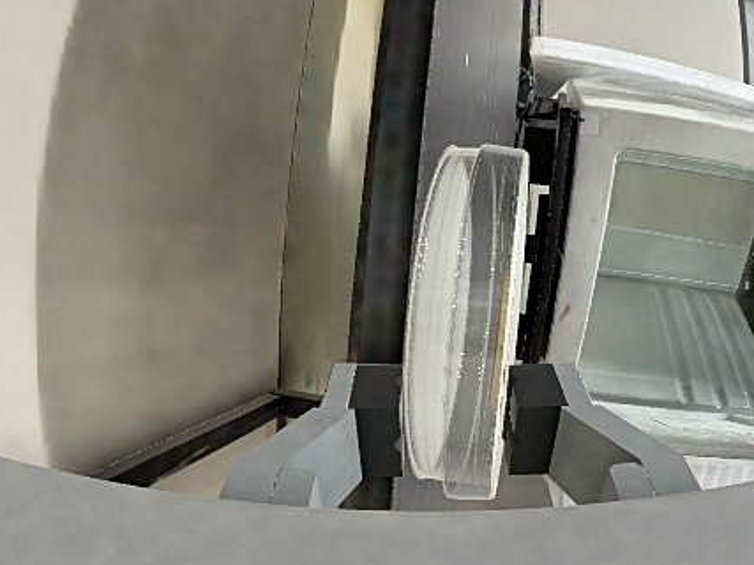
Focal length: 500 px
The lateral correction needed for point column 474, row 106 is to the right.
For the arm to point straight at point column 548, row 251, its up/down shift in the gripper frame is 8 centimeters down.
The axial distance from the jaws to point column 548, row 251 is 31 centimeters.
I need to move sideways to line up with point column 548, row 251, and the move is 10 centimeters to the right.
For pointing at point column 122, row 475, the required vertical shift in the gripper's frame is down.
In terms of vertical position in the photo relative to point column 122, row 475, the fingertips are further up.
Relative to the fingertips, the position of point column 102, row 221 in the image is higher.
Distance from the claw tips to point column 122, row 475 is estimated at 19 centimeters.
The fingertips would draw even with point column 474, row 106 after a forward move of 9 centimeters.
